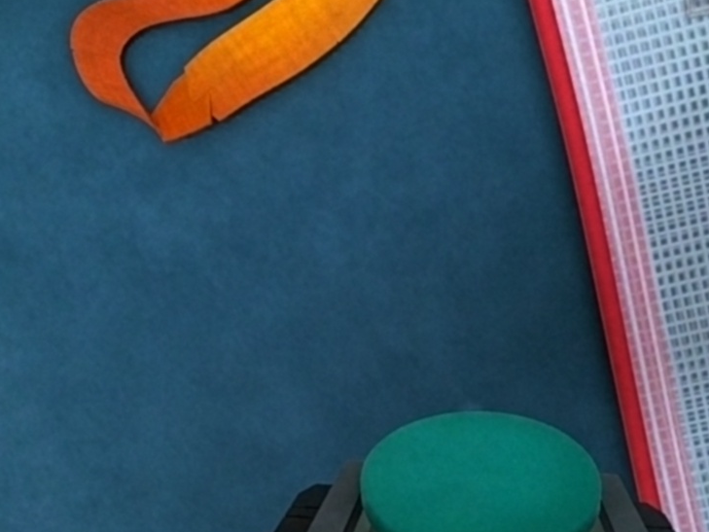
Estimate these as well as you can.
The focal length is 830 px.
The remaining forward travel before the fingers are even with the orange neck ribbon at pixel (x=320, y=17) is 0.074 meters.
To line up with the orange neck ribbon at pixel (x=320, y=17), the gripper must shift left.
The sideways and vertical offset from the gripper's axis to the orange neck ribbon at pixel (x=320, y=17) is 0.041 meters left and 0.103 meters up.
